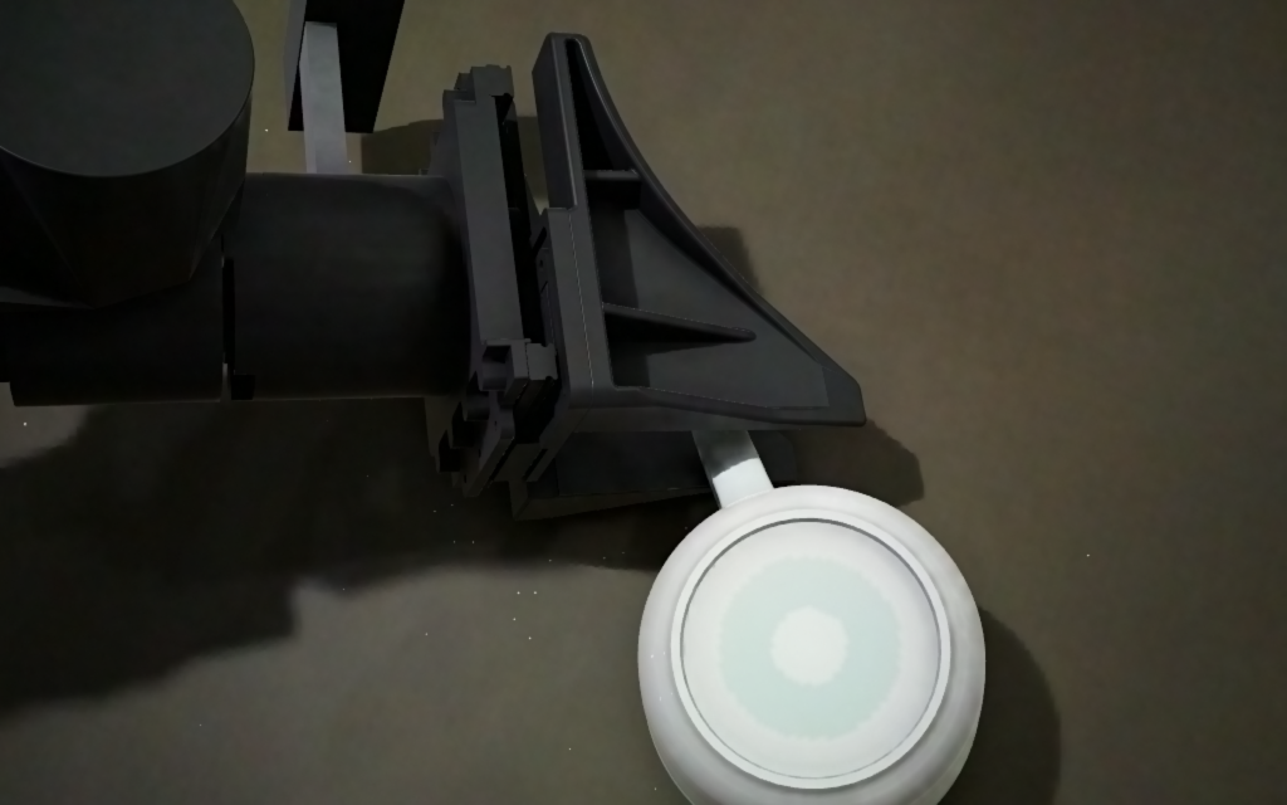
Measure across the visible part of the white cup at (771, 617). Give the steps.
True span ≈ 7.6 cm
Edges: (642, 617), (979, 617)
Span in pixels = 979 − 642 = 337 px
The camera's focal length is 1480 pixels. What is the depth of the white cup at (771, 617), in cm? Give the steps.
Distance = focal length × true span / span in pixels = 1480 × 7.6 / 337 = 33.4 cm
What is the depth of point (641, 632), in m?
0.345
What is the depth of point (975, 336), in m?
0.431
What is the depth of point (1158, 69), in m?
0.452
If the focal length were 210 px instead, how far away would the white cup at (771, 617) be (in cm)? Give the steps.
Distance = focal length × true span / span in pixels = 210 × 7.6 / 337 = 4.7 cm
